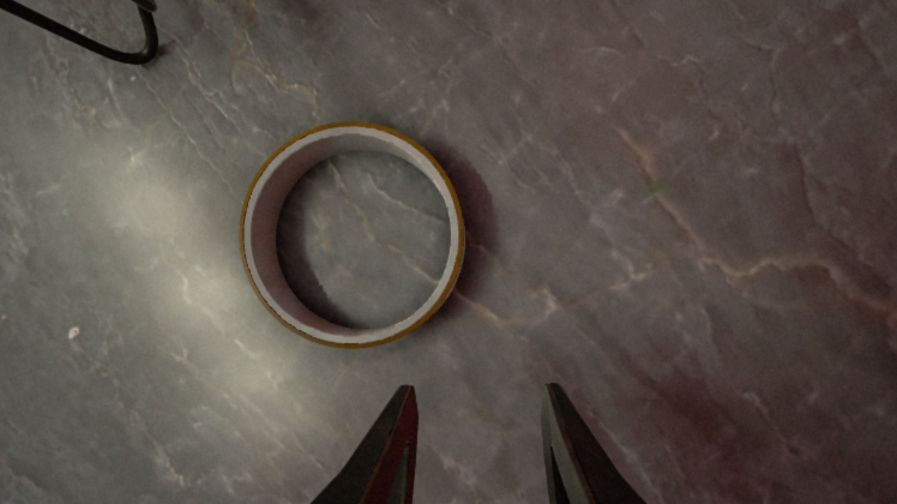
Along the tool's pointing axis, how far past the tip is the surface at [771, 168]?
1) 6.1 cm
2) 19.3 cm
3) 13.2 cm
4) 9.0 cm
4)

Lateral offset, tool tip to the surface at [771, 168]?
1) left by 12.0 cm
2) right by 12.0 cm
2)

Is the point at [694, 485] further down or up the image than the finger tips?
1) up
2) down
2)

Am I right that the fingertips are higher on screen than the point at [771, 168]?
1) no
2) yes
1)

